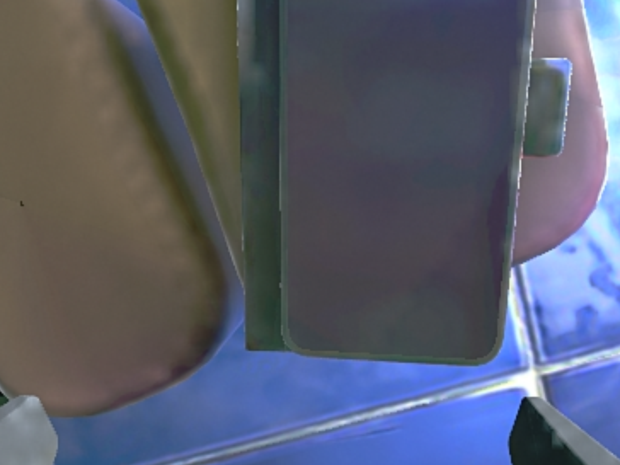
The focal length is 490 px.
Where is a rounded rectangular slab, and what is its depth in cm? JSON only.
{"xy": [402, 108], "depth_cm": 14.5}
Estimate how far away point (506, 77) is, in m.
0.140
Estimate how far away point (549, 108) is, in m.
0.148
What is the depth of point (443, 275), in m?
0.154
